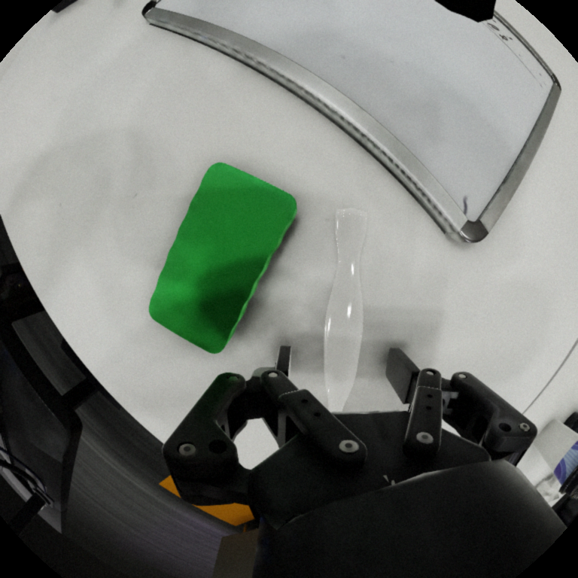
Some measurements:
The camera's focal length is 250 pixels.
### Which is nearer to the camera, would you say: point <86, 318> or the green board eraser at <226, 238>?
green board eraser at <226, 238>

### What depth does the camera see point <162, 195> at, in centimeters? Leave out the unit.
14.8

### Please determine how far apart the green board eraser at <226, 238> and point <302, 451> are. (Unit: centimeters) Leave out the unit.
10.9

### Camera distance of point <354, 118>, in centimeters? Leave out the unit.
12.1

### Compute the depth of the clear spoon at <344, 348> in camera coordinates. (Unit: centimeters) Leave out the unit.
15.2

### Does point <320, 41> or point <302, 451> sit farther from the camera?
point <320, 41>

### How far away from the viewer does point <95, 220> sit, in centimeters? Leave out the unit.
15.2

